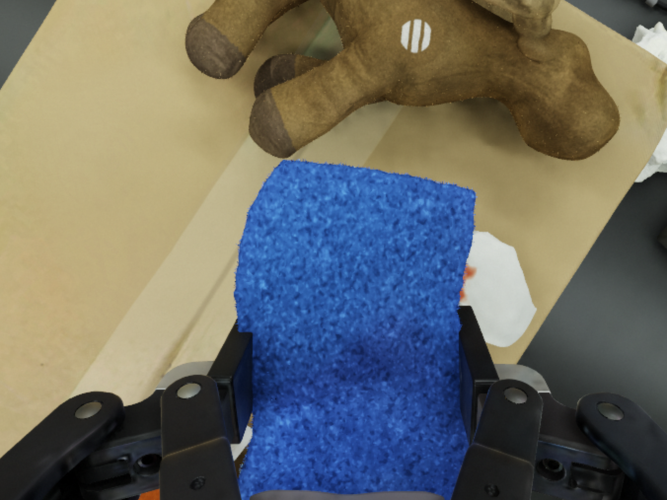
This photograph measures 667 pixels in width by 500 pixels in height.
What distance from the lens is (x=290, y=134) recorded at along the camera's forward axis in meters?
0.225

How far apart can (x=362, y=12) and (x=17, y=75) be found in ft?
0.716

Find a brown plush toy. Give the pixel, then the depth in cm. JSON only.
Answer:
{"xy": [297, 104], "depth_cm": 21.9}

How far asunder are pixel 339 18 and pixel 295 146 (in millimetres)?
68

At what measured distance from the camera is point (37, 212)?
0.945 feet

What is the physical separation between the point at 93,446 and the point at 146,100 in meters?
0.234

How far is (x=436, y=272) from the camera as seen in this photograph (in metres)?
0.128

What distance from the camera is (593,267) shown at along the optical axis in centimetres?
51.1

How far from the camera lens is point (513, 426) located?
0.298ft

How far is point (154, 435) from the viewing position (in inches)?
4.01

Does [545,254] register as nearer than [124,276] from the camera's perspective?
Yes

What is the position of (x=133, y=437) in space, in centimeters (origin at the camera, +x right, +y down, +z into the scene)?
(-4.1, 3.9, 10.1)

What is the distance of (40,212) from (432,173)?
23.9cm

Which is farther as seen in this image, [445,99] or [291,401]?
[445,99]

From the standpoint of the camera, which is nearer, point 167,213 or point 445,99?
point 445,99

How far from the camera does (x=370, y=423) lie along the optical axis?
131 mm

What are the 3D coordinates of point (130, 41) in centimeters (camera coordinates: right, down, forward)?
(-12.1, -12.7, 27.7)

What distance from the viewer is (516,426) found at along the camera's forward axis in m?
0.091
